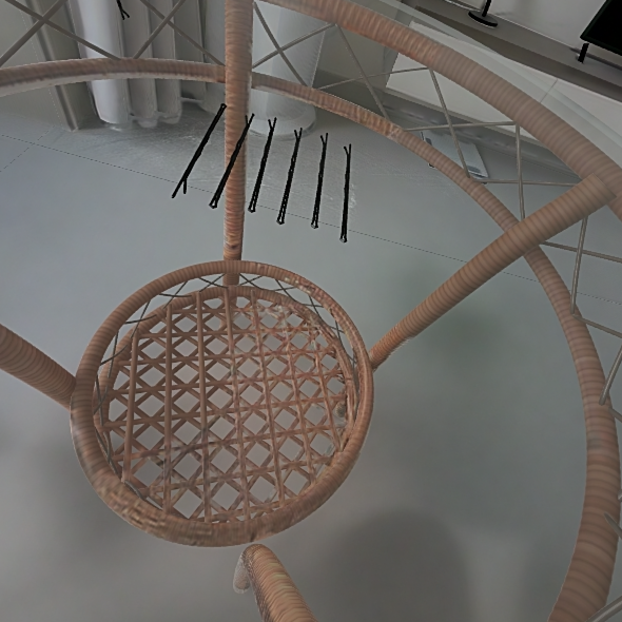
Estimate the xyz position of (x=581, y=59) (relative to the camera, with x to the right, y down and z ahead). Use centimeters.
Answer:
(84.8, -82.8, 93.4)

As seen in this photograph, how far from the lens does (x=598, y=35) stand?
0.88 meters

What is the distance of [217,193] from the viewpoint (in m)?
0.10

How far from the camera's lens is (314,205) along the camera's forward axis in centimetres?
10.7

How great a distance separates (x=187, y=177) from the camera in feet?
0.33

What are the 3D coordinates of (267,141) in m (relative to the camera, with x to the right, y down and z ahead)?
(-0.015, -0.068, 0.118)

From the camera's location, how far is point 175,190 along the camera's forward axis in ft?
0.32

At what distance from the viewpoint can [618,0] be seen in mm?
809

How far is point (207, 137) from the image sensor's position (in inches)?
4.39

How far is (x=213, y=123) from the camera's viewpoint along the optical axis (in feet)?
0.38

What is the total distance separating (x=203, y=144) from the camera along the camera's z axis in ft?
0.36
